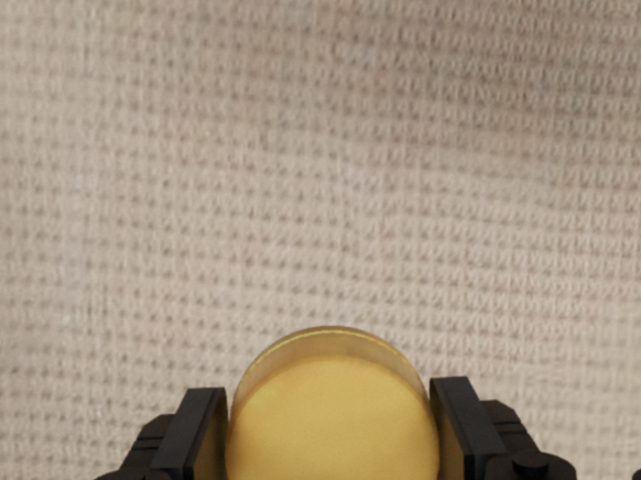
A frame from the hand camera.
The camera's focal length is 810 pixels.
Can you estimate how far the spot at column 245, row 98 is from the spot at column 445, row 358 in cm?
16.4 cm
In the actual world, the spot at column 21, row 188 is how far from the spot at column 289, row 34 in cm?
15.0 cm
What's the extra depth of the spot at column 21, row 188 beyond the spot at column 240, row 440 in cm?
25.3 cm
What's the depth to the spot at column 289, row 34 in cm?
38.6 cm
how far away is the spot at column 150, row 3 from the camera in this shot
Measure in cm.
38.3 cm
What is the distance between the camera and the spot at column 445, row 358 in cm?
41.3 cm
